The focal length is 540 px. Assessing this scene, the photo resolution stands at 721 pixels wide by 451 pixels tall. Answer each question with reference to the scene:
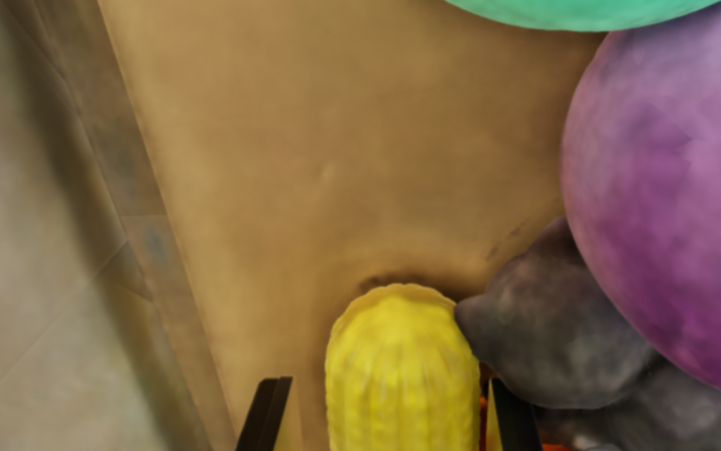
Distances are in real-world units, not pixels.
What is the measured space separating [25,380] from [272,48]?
74 millimetres

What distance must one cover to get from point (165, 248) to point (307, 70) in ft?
0.200

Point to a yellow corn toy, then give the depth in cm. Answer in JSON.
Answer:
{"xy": [382, 405], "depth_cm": 9.9}

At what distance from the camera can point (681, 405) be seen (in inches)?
3.70

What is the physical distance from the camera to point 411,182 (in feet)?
0.367

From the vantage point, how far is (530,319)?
0.321 feet

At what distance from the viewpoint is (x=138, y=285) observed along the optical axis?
139 mm

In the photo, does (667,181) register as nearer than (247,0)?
Yes

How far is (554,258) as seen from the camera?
0.102m

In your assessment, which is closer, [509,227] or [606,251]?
[606,251]

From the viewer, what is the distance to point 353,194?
0.113 metres

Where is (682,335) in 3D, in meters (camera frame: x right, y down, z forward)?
(0.042, 0.014, 0.069)

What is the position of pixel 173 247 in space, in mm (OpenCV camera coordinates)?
(-43, 4, 134)

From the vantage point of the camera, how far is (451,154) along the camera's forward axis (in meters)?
0.109

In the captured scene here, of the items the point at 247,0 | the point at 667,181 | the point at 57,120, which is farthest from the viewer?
the point at 57,120

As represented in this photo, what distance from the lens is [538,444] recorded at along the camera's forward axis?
9.8 centimetres

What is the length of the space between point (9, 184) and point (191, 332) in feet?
0.202

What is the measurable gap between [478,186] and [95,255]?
0.083m
